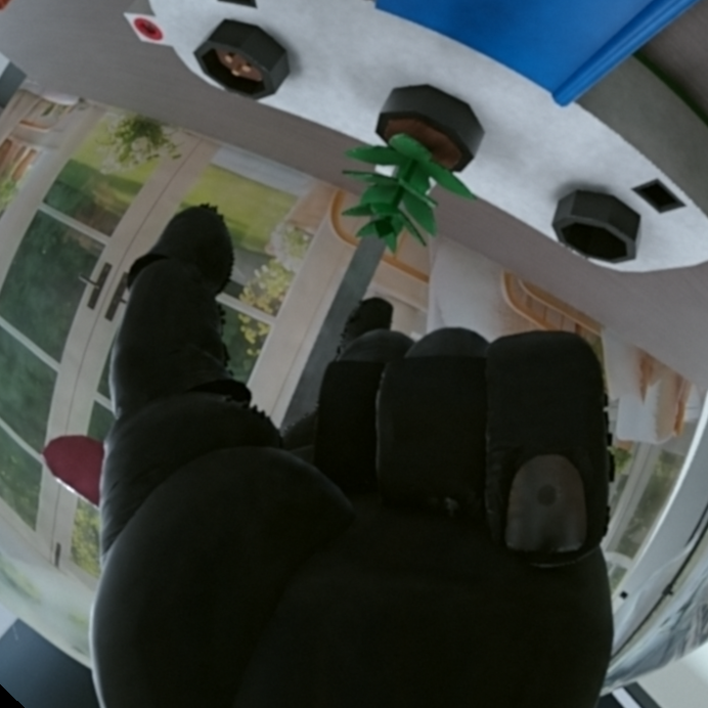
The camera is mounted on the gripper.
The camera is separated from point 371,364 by 6.5 cm.
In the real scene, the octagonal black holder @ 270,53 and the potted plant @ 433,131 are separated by 8.3 cm, point to point.
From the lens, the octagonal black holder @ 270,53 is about 12.1 cm away.
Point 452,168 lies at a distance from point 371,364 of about 13.1 cm.
